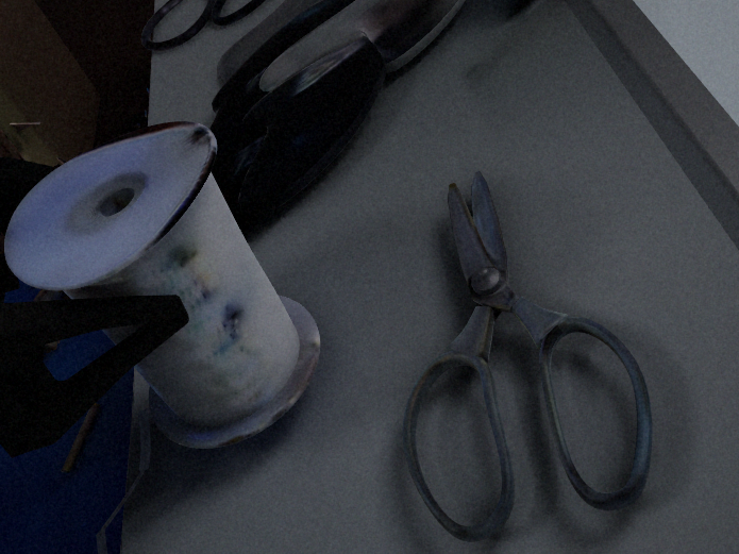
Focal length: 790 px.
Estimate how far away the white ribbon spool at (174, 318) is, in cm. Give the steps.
Real size ≈ 15.1 cm
Endpoints: (85, 152), (241, 441)
Apparent size = √((241 − 85)² + (441 − 152)²) = 328 px
Depth = focal length × real size ÷ apparent size = 790 × 15.1 ÷ 328 = 36.4 cm
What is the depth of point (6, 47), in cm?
94.8
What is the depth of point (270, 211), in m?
0.50
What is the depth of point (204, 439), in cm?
37.8
